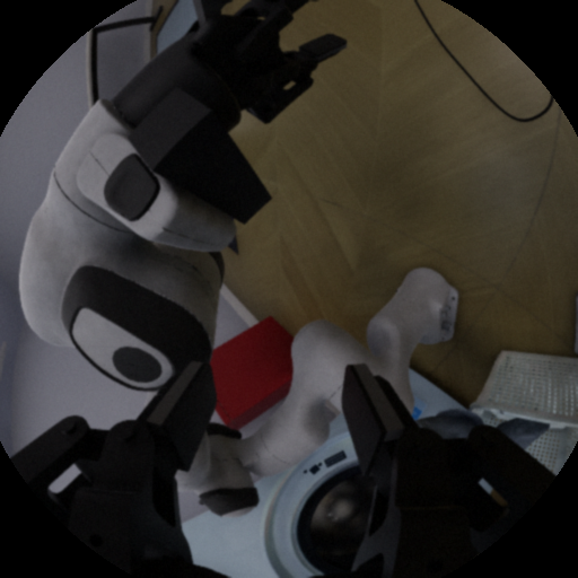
greater camera distance (the surface at <174, 82>, the white plastic basket at <488, 405>): The white plastic basket at <488, 405>.
range to the surface at <332, 388>: 32.2 centimetres.
further back: the surface at <316, 137> or the surface at <378, 318>: The surface at <316, 137>.
the surface at <511, 252> depth estimate: 29.7 centimetres.
nearer item, the surface at <483, 186> vs the surface at <47, 276>: The surface at <47, 276>.
